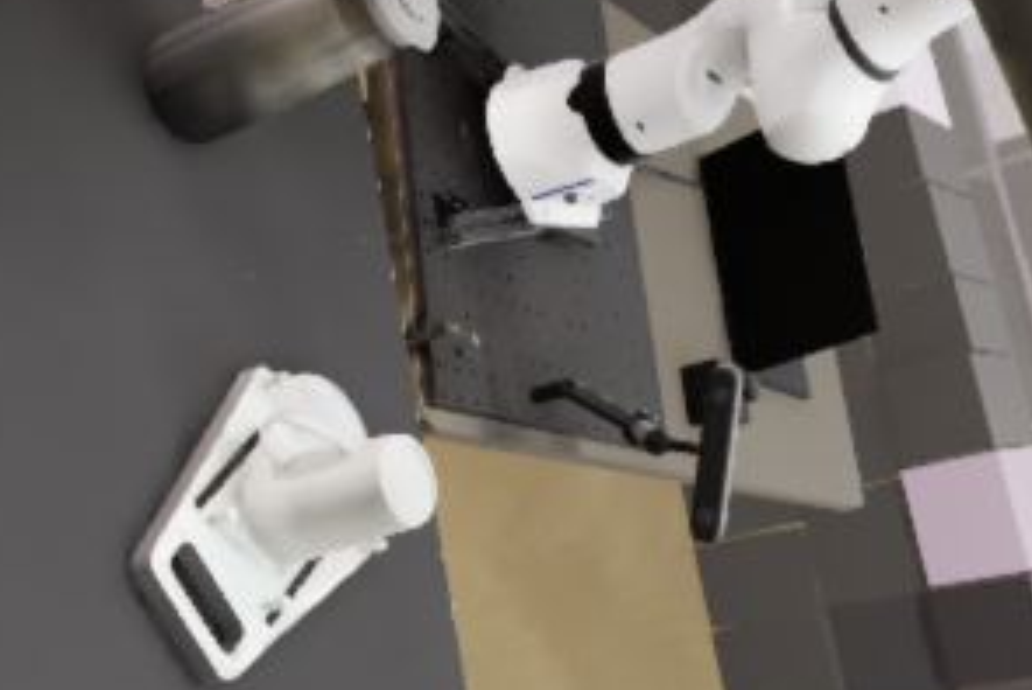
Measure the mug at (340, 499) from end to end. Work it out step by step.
True size ≈ 14.2 cm
Endpoints: (248, 479), (426, 518)
Apparent size = √((426 − 248)² + (518 − 479)²) = 182 px
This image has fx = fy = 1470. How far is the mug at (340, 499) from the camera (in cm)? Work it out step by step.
Distance from the camera = focal length × true size / apparent size = 1470 × 14.2 / 182 = 114.7 cm
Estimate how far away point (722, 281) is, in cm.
212.0
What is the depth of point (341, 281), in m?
1.336
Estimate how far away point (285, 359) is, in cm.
123.9
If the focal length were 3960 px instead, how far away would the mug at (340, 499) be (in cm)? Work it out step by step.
Distance from the camera = focal length × true size / apparent size = 3960 × 14.2 / 182 = 309.0 cm
